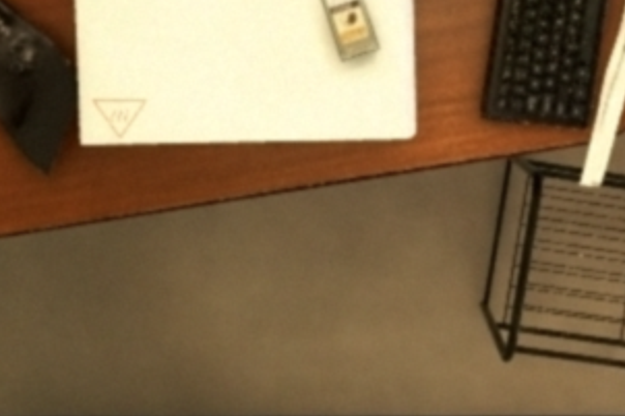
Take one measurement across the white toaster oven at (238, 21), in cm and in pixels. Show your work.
Physical span ≈ 35.4 cm
Endpoints: (76, 26), (413, 17)
Span in the image = √((413 - 76)² + (26 - 17)²) = 337 px
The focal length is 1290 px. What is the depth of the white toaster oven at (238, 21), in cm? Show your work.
Depth = focal length × physical span / span in the image = 1290 × 35.4 / 337 = 135.5 cm
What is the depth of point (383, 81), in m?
1.400
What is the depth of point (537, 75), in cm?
160.2
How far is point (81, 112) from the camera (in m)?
1.369
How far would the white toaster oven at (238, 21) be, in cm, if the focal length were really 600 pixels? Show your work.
Depth = focal length × physical span / span in the image = 600 × 35.4 / 337 = 63.0 cm
